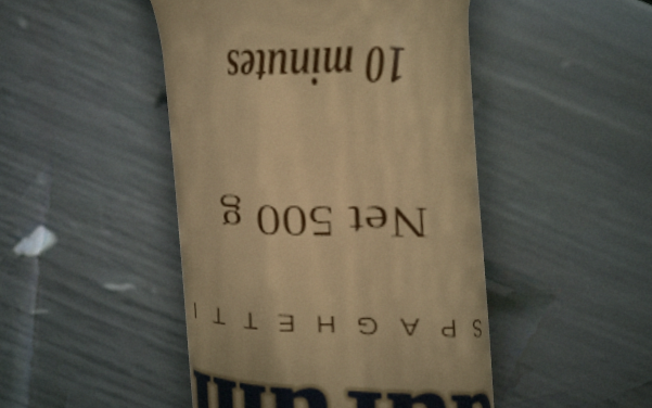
For the surface at (538, 207) and the surface at (260, 361), which is farther from the camera? -> The surface at (538, 207) is farther.
How far back from the lens is the surface at (508, 212)? -> The surface at (508, 212) sits about 16.7 cm away.
camera to the surface at (548, 18) longer than camera to the surface at (335, 168)? -> Yes.
Give me the range from the camera to the surface at (378, 328). -> The surface at (378, 328) sits about 13.6 cm away.
Quick one: depth of the surface at (82, 309)? -> The camera is 17.4 cm from the surface at (82, 309).
